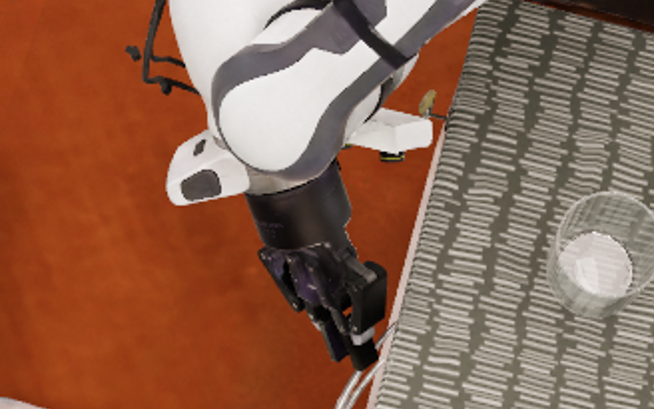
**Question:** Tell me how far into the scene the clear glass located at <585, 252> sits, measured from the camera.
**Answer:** 5.7 feet

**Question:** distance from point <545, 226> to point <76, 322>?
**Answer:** 2.4 feet

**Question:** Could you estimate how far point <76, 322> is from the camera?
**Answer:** 7.5 feet

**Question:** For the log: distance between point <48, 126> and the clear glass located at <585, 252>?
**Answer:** 2.6 feet

